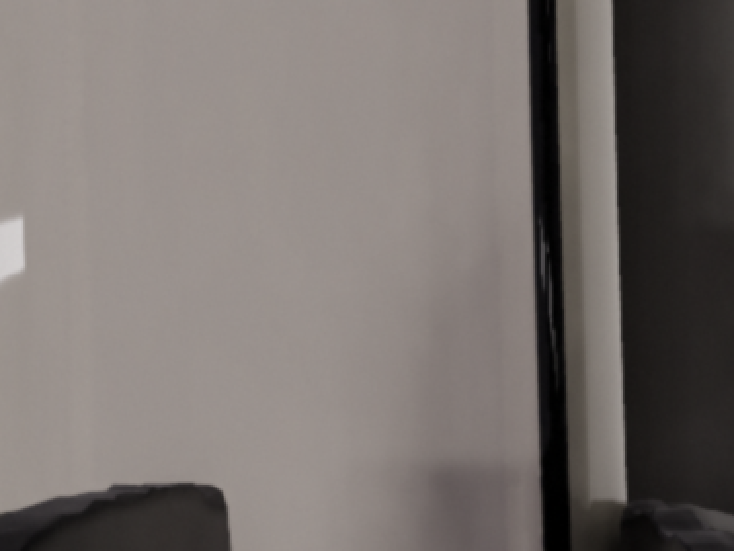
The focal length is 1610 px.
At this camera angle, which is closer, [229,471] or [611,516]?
[611,516]

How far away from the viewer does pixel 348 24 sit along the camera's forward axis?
163 mm

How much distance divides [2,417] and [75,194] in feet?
0.109

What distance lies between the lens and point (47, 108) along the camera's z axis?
0.701 feet

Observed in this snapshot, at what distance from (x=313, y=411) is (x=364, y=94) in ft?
0.109

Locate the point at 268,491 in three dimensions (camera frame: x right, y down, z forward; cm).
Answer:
(-1.1, 2.3, 17.3)

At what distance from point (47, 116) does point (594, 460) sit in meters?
0.125

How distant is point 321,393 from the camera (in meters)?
0.166

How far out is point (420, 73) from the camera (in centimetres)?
15.3

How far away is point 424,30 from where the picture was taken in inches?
6.02

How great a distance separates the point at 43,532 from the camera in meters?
0.072

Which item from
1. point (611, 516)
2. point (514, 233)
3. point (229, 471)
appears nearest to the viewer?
point (611, 516)

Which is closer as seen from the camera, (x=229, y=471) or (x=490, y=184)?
(x=490, y=184)

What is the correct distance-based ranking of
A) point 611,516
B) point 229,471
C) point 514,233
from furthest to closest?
point 229,471
point 514,233
point 611,516

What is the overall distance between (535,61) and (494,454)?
0.047 metres

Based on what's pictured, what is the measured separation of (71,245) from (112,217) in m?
0.011

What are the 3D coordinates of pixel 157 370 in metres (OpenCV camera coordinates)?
(-0.025, 0.011, 0.192)

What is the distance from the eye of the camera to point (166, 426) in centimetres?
19.0

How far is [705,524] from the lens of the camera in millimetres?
98

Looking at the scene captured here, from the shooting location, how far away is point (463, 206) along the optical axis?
0.147m

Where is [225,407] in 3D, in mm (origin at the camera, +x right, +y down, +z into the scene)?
(-16, 15, 180)

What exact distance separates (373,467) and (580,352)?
0.056 m
